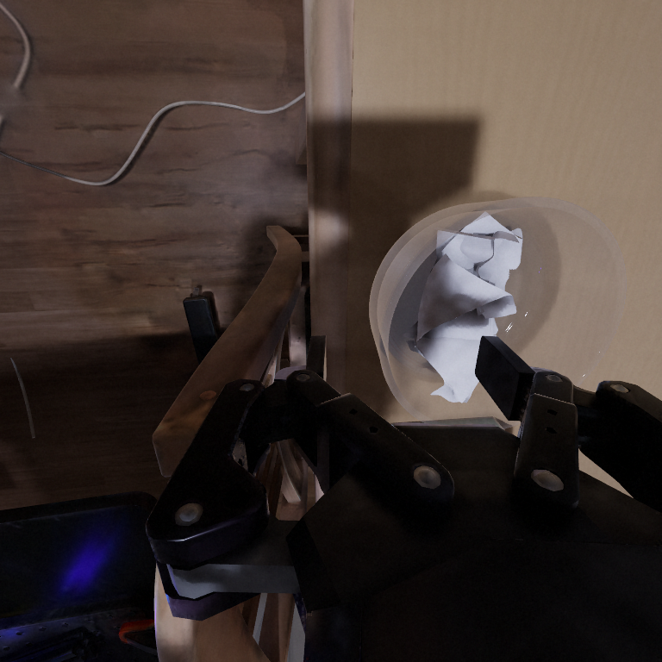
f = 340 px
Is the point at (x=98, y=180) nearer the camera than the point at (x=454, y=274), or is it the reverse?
The point at (x=454, y=274), it seems.
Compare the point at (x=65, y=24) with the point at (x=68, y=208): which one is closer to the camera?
Closer: the point at (x=65, y=24)
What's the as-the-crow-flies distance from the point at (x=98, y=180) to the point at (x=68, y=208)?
About 11.2 cm apart.
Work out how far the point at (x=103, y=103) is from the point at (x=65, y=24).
~15.1 cm
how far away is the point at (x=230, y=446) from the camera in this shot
About 8.7 cm.
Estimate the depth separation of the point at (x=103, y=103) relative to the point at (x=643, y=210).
54.9 cm more distance.
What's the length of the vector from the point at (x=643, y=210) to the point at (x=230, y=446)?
That's roughly 33.4 cm.
